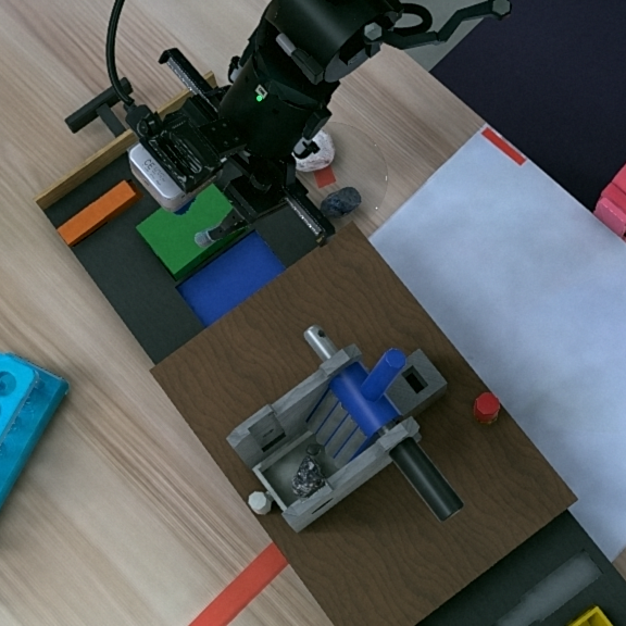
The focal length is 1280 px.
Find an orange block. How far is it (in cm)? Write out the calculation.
Position in the image: (104, 213)
Opposite edges: (63, 239), (132, 189)
Apparent size = sqrt((132 - 63)**2 + (239 - 189)**2) = 85 px
Actual size ~ 6.6 cm
Depth = focal length * actual size / apparent size = 1280 * 6.6 / 85 = 99.4 cm
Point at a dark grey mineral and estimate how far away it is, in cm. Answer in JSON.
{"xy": [313, 480], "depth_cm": 85.4}
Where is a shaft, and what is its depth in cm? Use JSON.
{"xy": [401, 455], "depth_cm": 77.8}
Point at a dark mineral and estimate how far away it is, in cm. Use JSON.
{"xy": [341, 200], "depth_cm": 98.1}
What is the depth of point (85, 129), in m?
1.04
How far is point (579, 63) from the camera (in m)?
1.25
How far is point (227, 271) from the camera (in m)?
0.99
